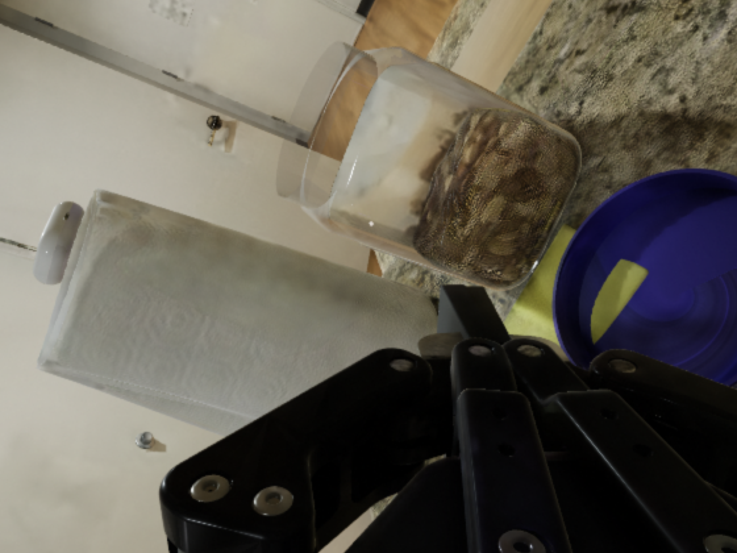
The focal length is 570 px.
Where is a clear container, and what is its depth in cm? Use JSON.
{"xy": [357, 113], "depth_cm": 32.6}
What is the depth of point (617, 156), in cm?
35.2
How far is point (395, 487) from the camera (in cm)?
11.9
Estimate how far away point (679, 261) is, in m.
0.28
